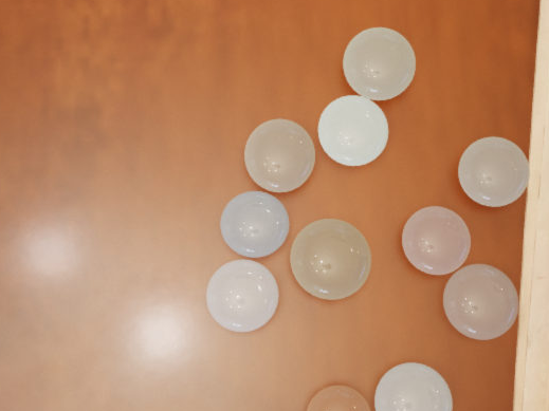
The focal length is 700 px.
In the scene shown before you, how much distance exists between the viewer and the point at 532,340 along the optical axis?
7.28 inches

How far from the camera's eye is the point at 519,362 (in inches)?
7.27

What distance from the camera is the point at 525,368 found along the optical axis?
184 millimetres

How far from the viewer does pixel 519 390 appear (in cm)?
18.3

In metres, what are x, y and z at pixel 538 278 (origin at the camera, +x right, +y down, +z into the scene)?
(0.070, 0.019, 0.188)

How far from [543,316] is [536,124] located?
53 millimetres

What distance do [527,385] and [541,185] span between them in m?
0.053

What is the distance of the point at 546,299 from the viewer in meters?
0.187

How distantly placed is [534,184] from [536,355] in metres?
0.046

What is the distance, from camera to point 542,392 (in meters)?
0.183

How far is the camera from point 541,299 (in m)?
0.187

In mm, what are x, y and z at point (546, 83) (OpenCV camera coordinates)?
(77, -34, 198)

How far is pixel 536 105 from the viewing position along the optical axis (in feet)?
0.645

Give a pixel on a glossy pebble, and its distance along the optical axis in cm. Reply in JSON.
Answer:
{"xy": [256, 301], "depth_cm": 17.8}
